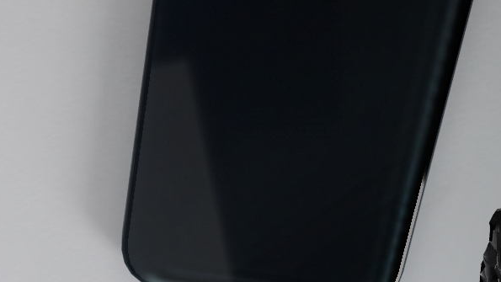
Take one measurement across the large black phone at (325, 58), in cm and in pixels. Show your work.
Physical size ≈ 8.0 cm
Opposite edges: (148, 35), (454, 76)
Size in the image = √((454 - 148)² + (76 - 35)²) = 309 px
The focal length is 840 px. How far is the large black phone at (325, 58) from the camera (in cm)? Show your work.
Distance = focal length × physical size / size in the image = 840 × 8.0 / 309 = 21.7 cm
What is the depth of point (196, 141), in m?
0.223
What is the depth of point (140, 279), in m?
0.237
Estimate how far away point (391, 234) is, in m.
0.231
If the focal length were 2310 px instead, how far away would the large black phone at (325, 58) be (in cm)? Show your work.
Distance = focal length × physical size / size in the image = 2310 × 8.0 / 309 = 59.8 cm
